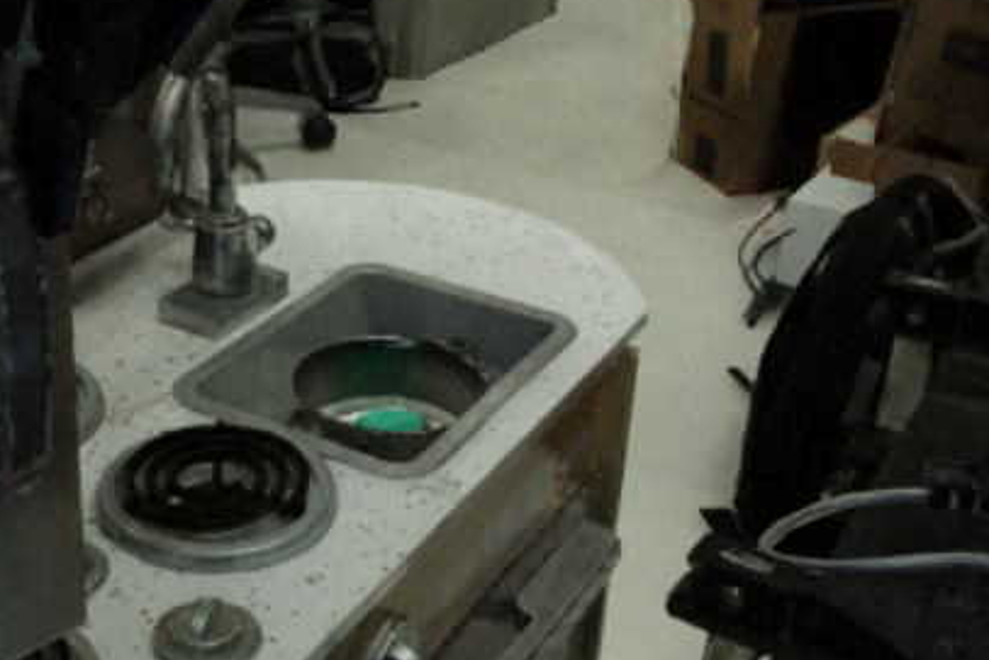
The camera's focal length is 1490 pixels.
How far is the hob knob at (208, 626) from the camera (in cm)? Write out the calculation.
Real size ≈ 3.4 cm
Edge pixels: (172, 643), (235, 615)
Size in pixels = √((235 - 172)² + (643 - 615)²) = 69 px
Distance from the camera = focal length × real size / size in pixels = 1490 × 3.4 / 69 = 73.4 cm
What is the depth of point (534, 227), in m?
1.20
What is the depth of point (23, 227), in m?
0.34
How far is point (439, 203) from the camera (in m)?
1.25
